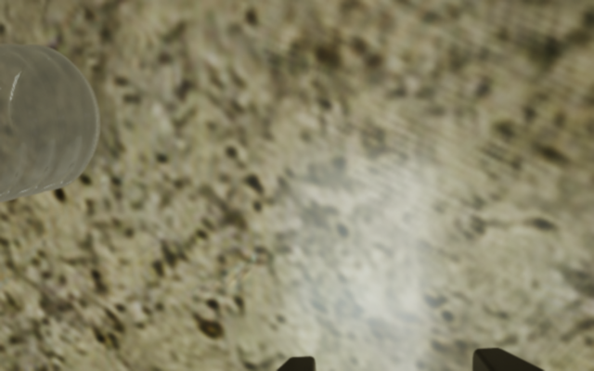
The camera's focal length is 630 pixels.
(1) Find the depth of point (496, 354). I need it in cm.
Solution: 9.7 centimetres
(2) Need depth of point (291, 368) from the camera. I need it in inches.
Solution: 3.8 inches
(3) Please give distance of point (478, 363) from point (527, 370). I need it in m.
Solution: 0.010 metres
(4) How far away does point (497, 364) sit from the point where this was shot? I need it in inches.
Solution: 3.7 inches
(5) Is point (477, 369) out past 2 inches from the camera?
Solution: yes
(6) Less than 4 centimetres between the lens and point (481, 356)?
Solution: no
